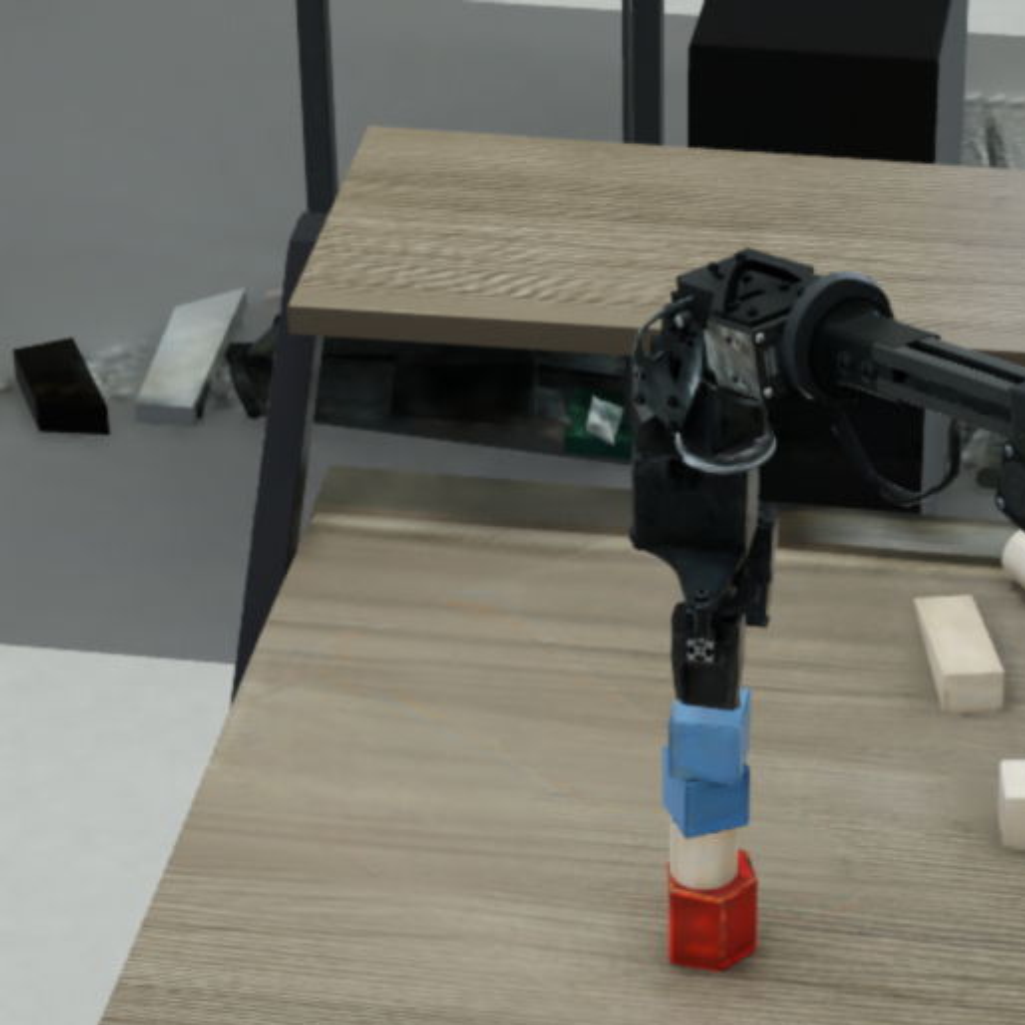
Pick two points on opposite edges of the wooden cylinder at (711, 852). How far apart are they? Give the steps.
Actual span ~ 2.9 cm
Endpoints: (670, 852), (737, 852)
Span in the image = 737 - 670 = 67 px
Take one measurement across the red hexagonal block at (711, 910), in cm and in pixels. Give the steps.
Actual span ~ 3.9 cm
Endpoints: (668, 910), (757, 910)
Span in the image = 757 - 668 = 89 px
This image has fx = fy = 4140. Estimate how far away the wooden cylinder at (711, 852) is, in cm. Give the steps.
Depth = focal length * actual span / span in the image = 4140 * 2.9 / 67 = 179.2 cm
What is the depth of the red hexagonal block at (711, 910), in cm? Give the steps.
Depth = focal length * actual span / span in the image = 4140 * 3.9 / 89 = 181.4 cm
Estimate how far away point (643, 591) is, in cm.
202.2
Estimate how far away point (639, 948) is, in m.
1.792
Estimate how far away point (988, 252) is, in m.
2.031
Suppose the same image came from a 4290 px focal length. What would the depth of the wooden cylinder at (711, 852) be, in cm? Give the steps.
Depth = focal length * actual span / span in the image = 4290 * 2.9 / 67 = 185.7 cm
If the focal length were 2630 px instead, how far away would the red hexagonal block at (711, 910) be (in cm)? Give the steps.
Depth = focal length * actual span / span in the image = 2630 * 3.9 / 89 = 115.2 cm
